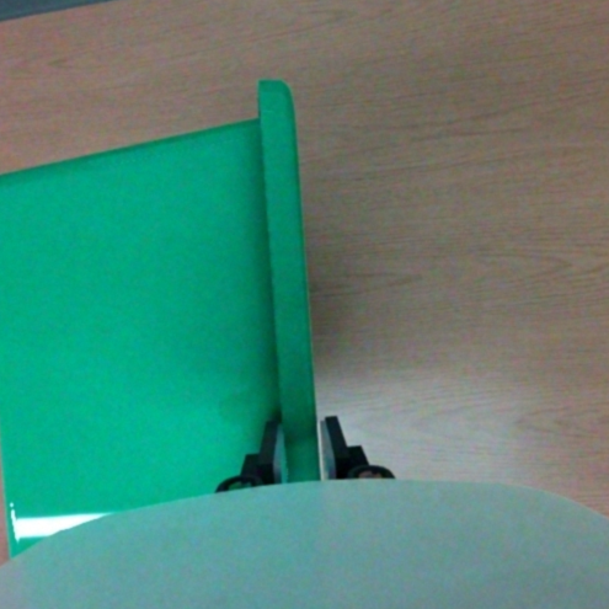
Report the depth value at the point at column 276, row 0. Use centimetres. 53.9 cm
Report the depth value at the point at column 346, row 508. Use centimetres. 6.1 cm
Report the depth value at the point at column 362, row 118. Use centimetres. 53.1 cm
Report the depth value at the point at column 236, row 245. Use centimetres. 14.8 cm
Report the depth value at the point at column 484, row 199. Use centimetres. 51.6 cm
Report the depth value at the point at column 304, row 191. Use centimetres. 54.5 cm
